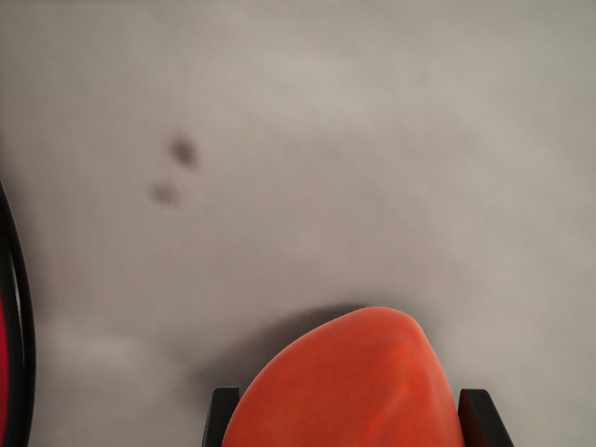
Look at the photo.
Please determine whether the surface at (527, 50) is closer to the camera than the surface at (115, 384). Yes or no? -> yes
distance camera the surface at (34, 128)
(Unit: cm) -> 15.3 cm
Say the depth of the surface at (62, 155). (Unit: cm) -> 15.6 cm
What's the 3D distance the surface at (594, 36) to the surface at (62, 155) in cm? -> 12.7 cm
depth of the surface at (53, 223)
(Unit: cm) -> 16.1 cm
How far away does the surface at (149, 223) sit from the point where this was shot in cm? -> 16.1 cm
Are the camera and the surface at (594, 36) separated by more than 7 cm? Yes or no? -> yes
